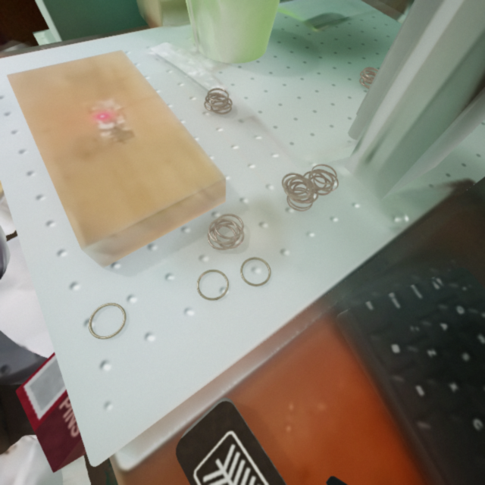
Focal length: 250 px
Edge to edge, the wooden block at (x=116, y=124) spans 0.09 metres.
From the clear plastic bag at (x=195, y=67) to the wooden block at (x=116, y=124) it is 0.13 metres.
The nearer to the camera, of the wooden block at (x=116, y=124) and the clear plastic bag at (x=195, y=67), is the wooden block.
